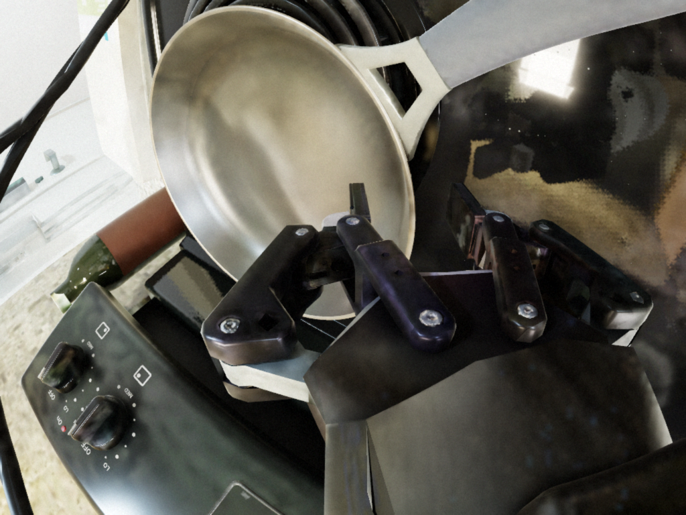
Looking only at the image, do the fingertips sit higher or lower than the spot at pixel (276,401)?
higher
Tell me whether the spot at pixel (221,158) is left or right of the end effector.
left
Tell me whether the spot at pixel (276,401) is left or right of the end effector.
left
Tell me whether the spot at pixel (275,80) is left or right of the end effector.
left
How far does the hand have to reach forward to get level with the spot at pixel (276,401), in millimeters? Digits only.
22
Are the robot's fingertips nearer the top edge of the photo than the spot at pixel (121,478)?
yes
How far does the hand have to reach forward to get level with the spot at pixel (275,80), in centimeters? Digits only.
6.3
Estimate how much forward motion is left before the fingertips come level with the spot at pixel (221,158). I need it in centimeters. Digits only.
10.3
